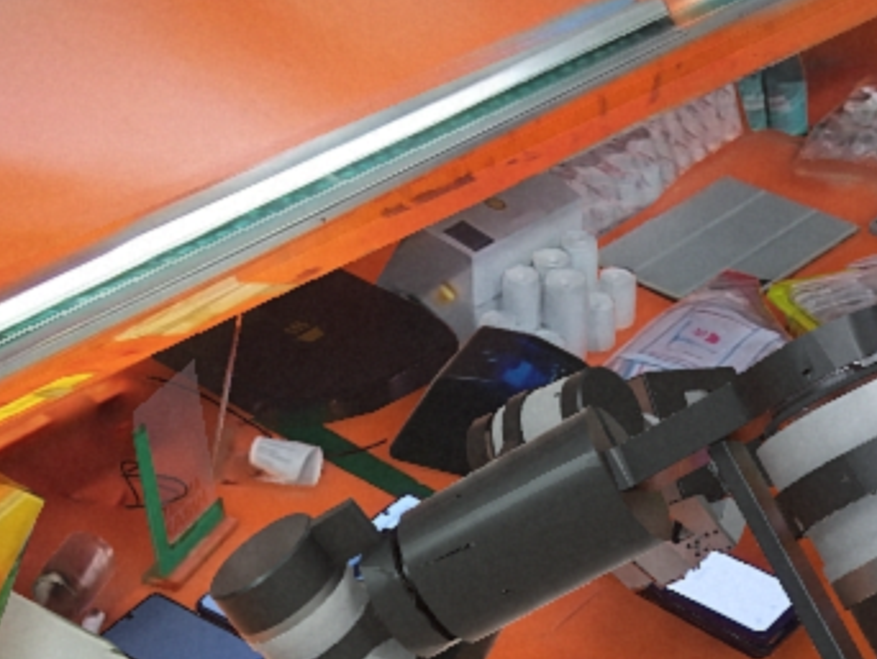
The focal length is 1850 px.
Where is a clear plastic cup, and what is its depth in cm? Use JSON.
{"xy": [73, 560], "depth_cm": 160.5}
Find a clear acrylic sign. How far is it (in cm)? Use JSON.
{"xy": [185, 524], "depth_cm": 166.8}
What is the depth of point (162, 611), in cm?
160.6
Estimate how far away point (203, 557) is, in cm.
166.5
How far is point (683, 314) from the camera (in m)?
1.863
